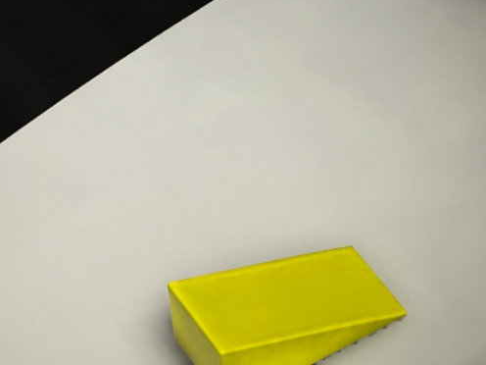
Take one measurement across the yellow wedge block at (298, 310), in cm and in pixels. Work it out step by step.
Real size ≈ 6.3 cm
Edges: (174, 337), (390, 291)
Size in the image = √((390 - 174)² + (337 - 291)²) = 221 px
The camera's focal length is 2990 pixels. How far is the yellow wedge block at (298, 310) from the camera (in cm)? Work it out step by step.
Depth = focal length × real size / size in the image = 2990 × 6.3 / 221 = 85.2 cm
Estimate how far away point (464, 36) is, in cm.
91.4
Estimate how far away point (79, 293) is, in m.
0.865
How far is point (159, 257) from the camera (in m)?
0.871
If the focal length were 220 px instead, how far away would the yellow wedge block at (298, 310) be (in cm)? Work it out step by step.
Depth = focal length × real size / size in the image = 220 × 6.3 / 221 = 6.3 cm
